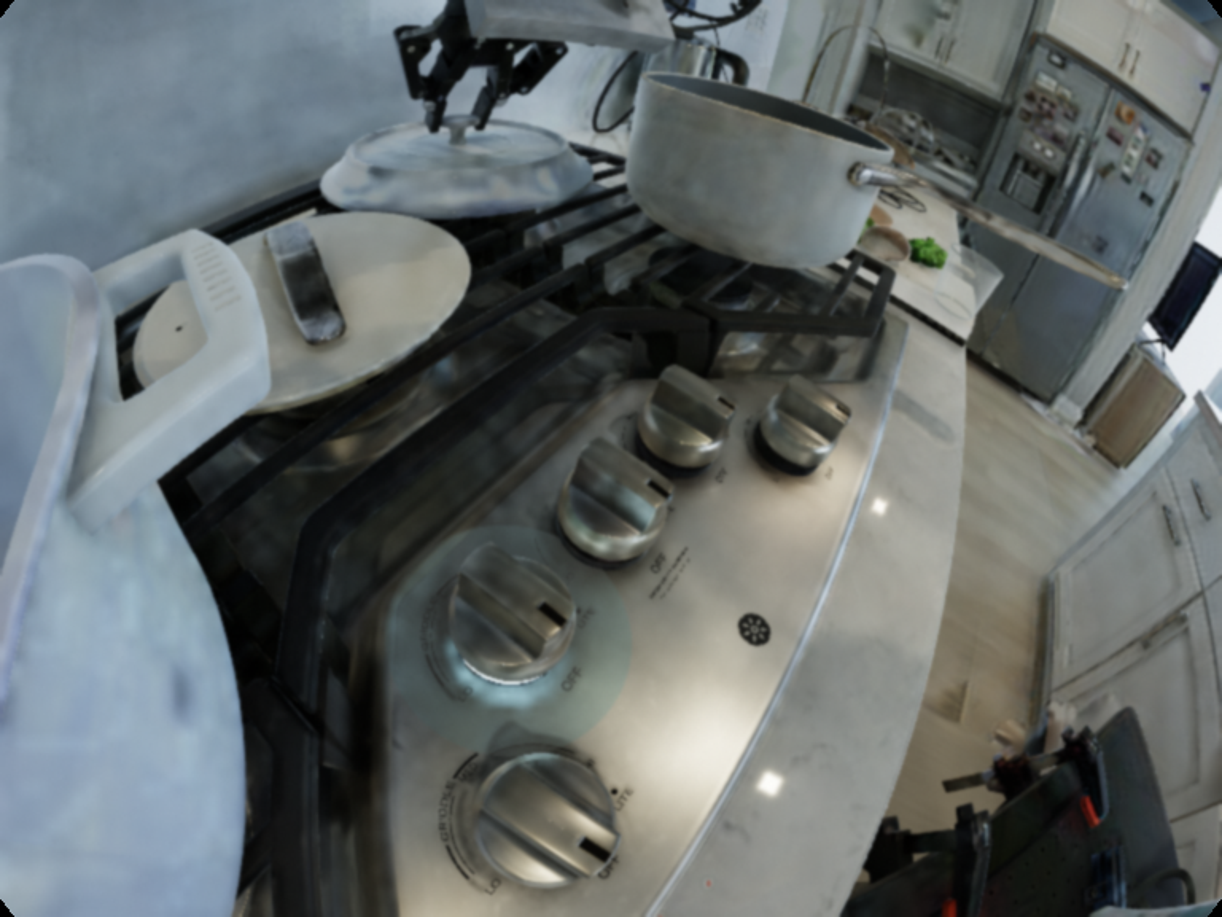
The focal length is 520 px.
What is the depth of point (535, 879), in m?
0.110
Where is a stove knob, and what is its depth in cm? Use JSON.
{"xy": [691, 427], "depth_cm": 23.2}
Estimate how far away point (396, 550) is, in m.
0.230
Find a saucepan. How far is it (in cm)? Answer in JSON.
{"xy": [823, 179], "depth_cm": 27.1}
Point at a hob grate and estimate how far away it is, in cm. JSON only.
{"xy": [307, 586], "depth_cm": 14.5}
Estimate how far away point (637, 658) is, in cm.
18.5
